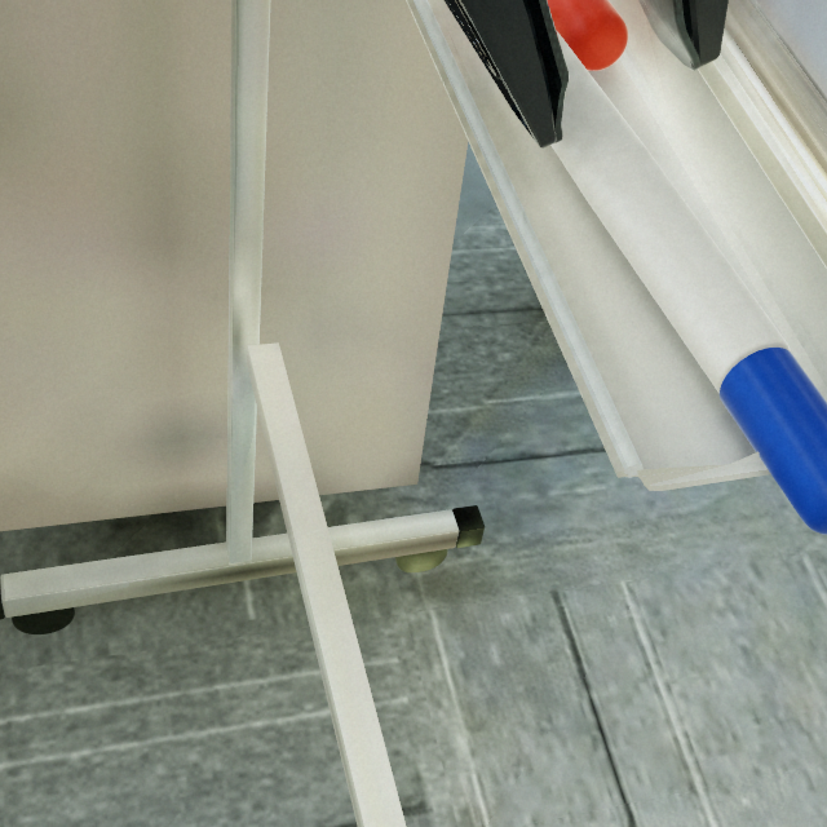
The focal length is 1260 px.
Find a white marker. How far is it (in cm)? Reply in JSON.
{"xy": [619, 191], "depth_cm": 17.4}
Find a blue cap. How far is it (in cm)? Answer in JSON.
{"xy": [800, 425], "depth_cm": 15.0}
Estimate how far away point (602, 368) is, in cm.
16.4
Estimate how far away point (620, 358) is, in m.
0.166
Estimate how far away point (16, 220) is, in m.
0.774
